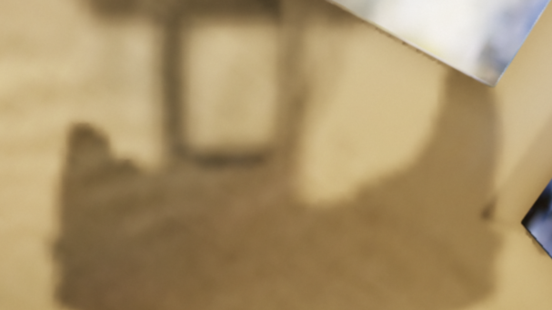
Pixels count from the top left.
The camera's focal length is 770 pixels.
[request] What's the depth of point (x=440, y=43) in this frame? Reply in plain English.
[reply] 6.6 inches, roughly.
[request] Under 20 inches from the camera, point (x=550, y=242)?
[reply] Yes
[request] Which is closer to where the photo was taken from, point (x=409, y=37) or point (x=537, y=240)? Reply in plain English.
[reply] Point (x=409, y=37) is closer.
[request] Estimate the camera's range to point (x=461, y=0). Reply in plain English.
[reply] Looks like 6.6 inches.
[request] depth from camera for point (x=481, y=71)
Reply in plain English.
[reply] Roughly 6.8 inches from the viewpoint.
[request] distance point (x=461, y=0) and point (x=516, y=46)
Reply in plain English.
[reply] Somewhere around 0.6 inches.
[request] Depth to point (x=516, y=46), please. Reply in plain English.
[reply] 6.7 inches from the camera.
[request] Please estimate how far point (x=440, y=43) lies from point (x=550, y=242). Reply in plain English.
[reply] roughly 2.7 inches
